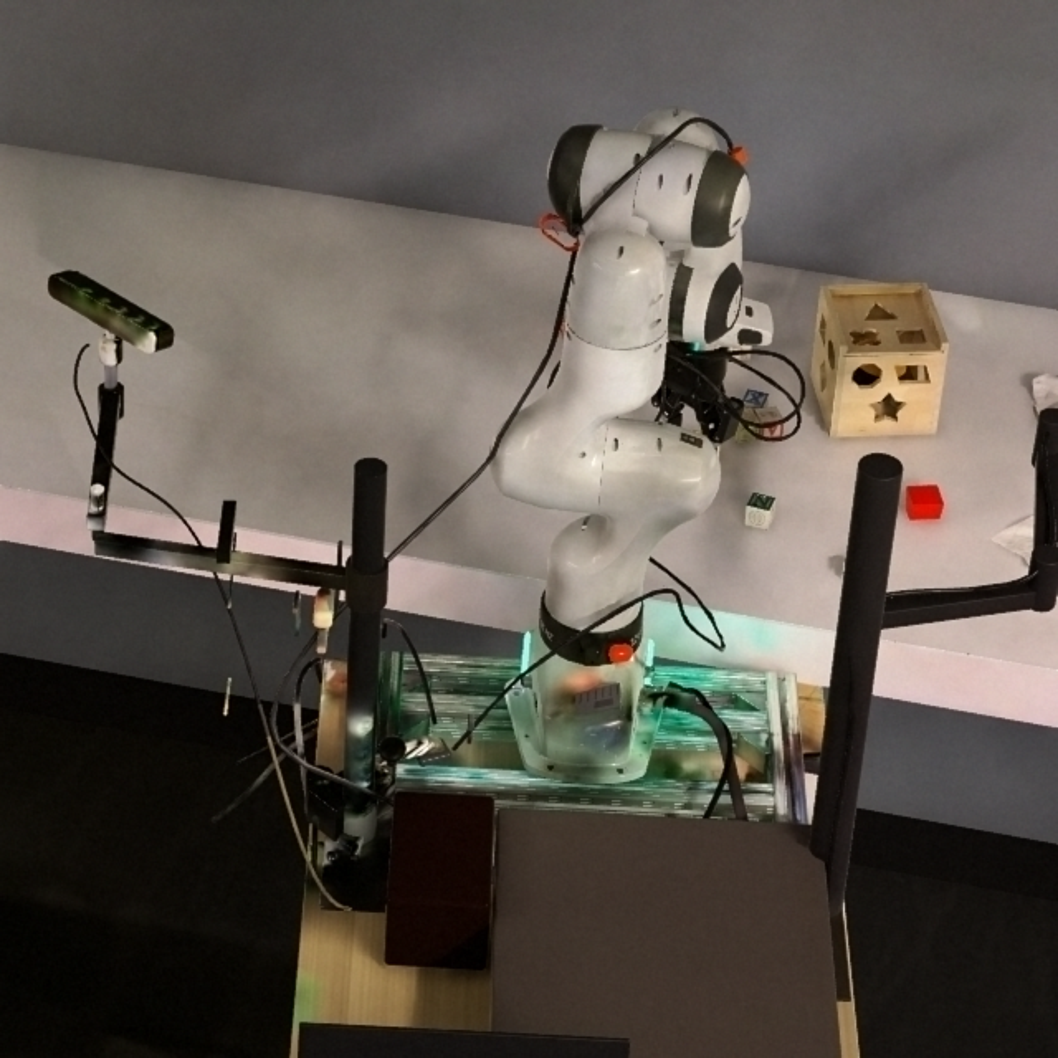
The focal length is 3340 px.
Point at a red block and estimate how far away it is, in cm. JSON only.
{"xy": [933, 506], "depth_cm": 412.7}
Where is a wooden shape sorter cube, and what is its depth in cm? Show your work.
Position in the image: (905, 338)
Opposite edges: (877, 284), (881, 436)
Apparent size = √((881 − 877)² + (436 − 284)²) = 152 px
Actual size ≈ 19.8 cm
Depth = focal length × actual size ÷ apparent size = 3340 × 19.8 ÷ 152 = 435.1 cm
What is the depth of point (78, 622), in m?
5.277
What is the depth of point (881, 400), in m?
4.305
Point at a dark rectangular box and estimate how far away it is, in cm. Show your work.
Position in the image: (455, 921)
Opposite edges: (435, 966), (444, 793)
Apparent size = √((444 − 435)² + (966 − 793)²) = 173 px
Actual size ≈ 19.6 cm
Depth = focal length × actual size ÷ apparent size = 3340 × 19.6 ÷ 173 = 378.4 cm
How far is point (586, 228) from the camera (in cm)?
355.2
